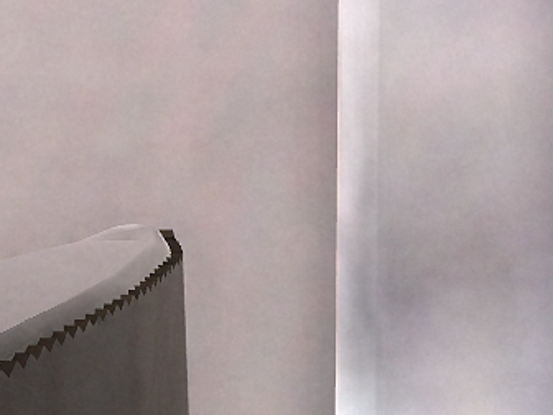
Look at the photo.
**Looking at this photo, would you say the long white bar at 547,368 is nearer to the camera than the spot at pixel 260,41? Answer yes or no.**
yes

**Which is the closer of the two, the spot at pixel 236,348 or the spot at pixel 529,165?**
the spot at pixel 529,165

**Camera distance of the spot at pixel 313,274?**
11.3 cm

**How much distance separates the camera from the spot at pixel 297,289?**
11.3 cm

